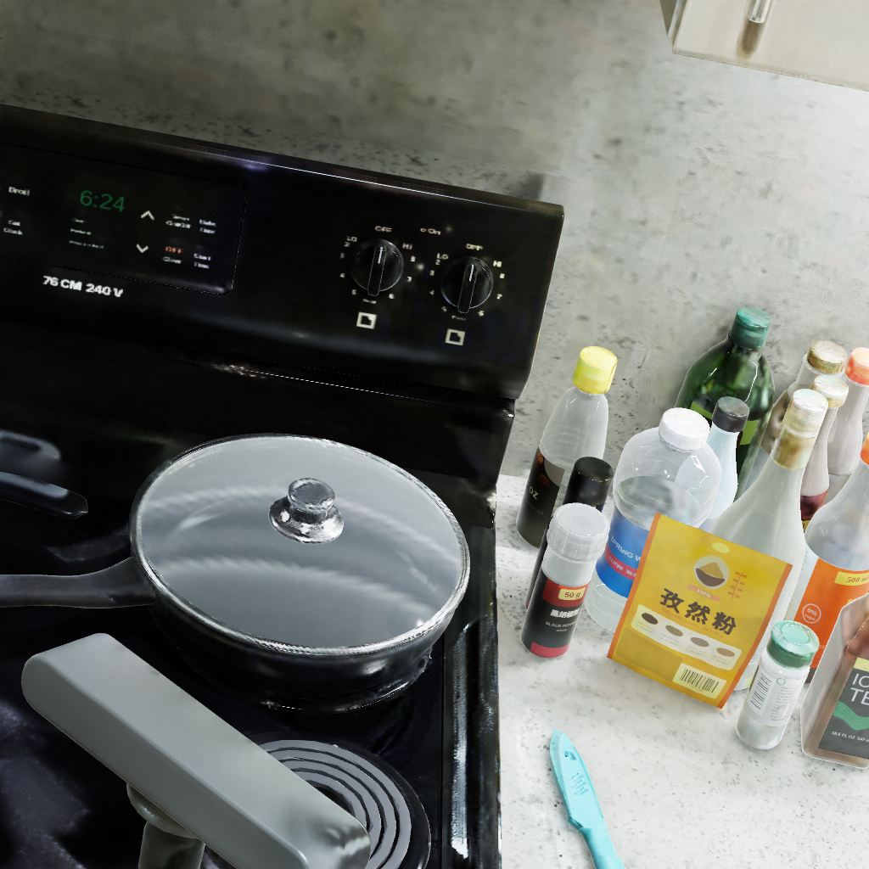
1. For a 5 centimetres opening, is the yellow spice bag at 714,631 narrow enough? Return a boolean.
false
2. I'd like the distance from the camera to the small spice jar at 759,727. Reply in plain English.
About 180 centimetres.
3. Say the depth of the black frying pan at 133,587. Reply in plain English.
It's roughly 163 centimetres from the lens.
